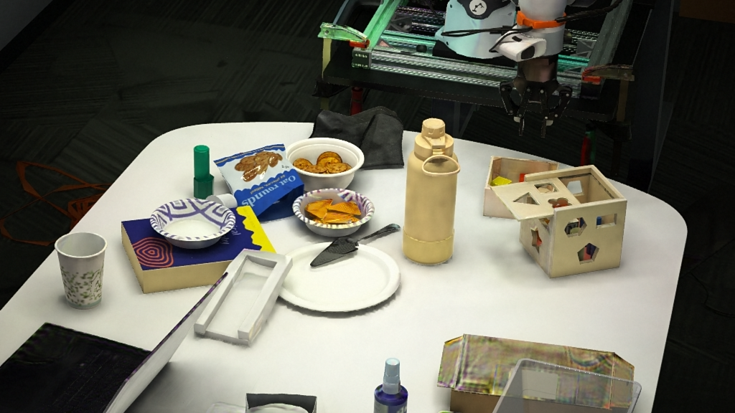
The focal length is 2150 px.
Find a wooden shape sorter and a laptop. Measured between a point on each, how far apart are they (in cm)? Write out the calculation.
Wooden shape sorter: pixel (565, 251), depth ≈ 383.9 cm
Laptop: pixel (82, 366), depth ≈ 353.6 cm
Gap across the image ≈ 84.3 cm
Depth gap = 383.9 − 353.6 = 30.3 cm
Distance = √(gap across the image² + depth gap²) = √(84.3² + 30.3²) = 89.6 cm
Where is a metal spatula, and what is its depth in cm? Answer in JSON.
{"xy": [342, 244], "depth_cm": 390.8}
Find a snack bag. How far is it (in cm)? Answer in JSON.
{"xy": [258, 186], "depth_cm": 403.5}
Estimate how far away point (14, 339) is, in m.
3.623
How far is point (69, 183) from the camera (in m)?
5.604
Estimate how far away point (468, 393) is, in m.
3.456
